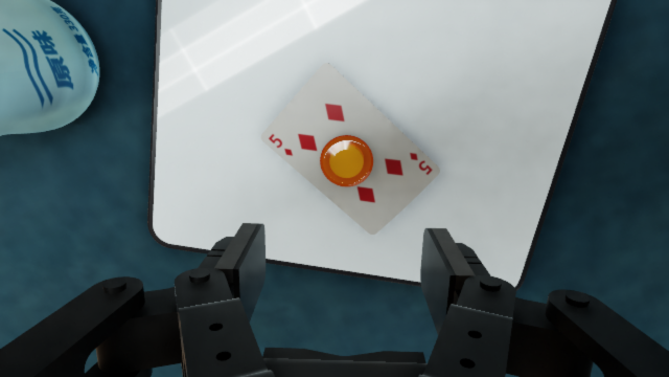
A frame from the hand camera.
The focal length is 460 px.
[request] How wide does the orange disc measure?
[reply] approximately 2.8 cm
